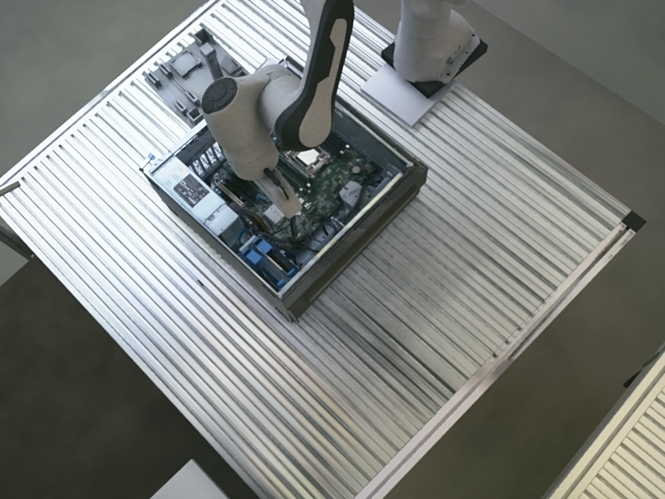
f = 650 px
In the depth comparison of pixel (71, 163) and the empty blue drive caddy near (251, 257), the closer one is the empty blue drive caddy near (251, 257).
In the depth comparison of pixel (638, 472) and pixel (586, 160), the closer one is pixel (638, 472).
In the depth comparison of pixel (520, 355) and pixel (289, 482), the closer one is pixel (289, 482).
